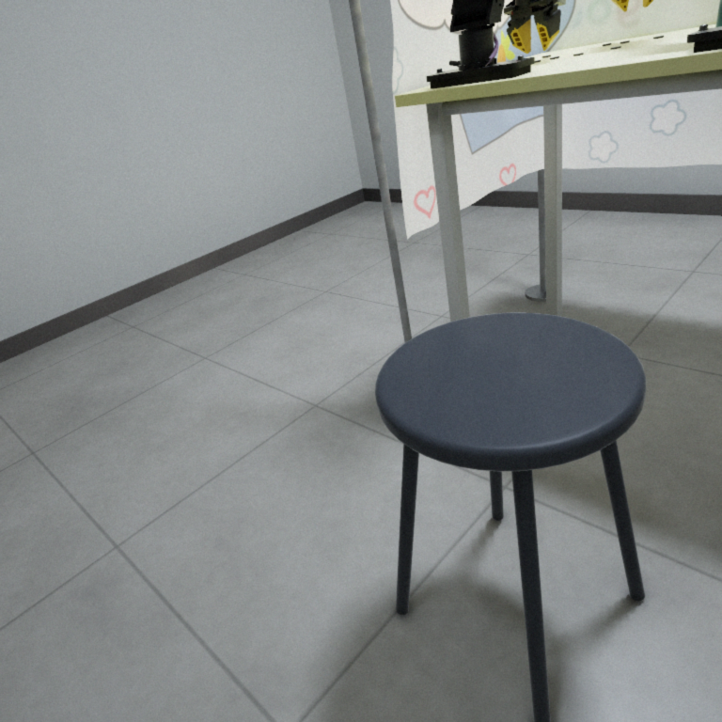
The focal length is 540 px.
Q: Distance from camera to the spot at pixel 218,305: does it exceed 100 centimetres? Reply YES or NO.
A: YES
Q: If I'm looking through this camera, how far away is the stool at 560,409?
A: 57 centimetres
Q: Camera-to-spot at pixel 133,399 range?
A: 175 centimetres
Q: Am I right that the spot at pixel 243,327 is closer to the camera than the spot at pixel 262,548, or not? Reply YES or NO.
A: NO
Q: I need to know which is nearer the camera, the spot at pixel 431,333 or the spot at pixel 512,190.
A: the spot at pixel 431,333
Q: Depth reading at the spot at pixel 376,222?
A: 303 centimetres
